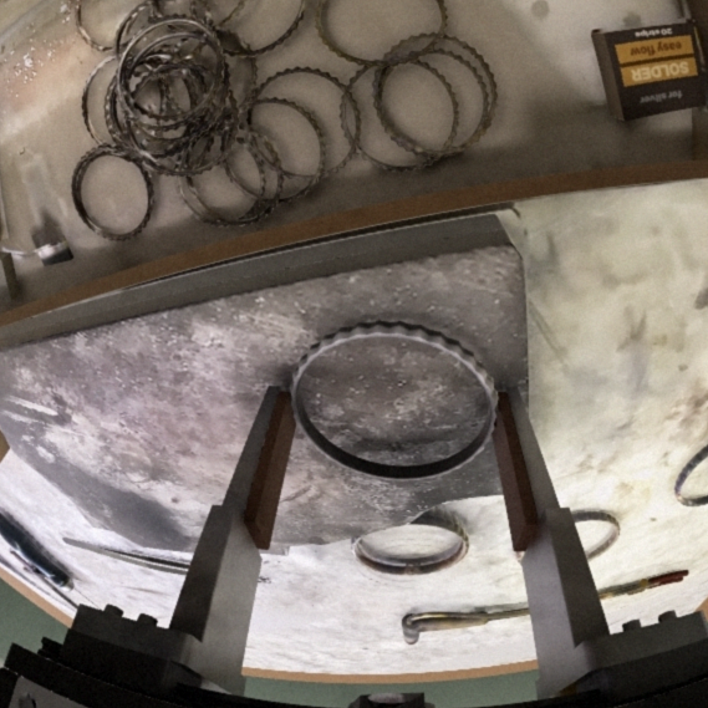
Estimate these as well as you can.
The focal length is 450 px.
Next, the distance between the surface at (154, 238) and the metal blowtorch near (461, 619). [inches] Use a full sentence.
Going straight from the surface at (154, 238) to the metal blowtorch near (461, 619) covers 14.1 inches.
which of the small solder box near (641, 60) and the metal blowtorch near (461, 619) does the camera see from farther away
Use a full sentence.
As for the small solder box near (641, 60) and the metal blowtorch near (461, 619), the farther away is the metal blowtorch.
Estimate the distance that separates the small solder box near (641, 60) and the dark grey bangle near (373, 469). [inches] Use a full sentence.
The small solder box near (641, 60) and the dark grey bangle near (373, 469) are 9.9 inches apart.
i need the depth for the surface at (494, 136)
[inches] Use a full sentence.
The camera depth at the surface at (494, 136) is 9.2 inches.
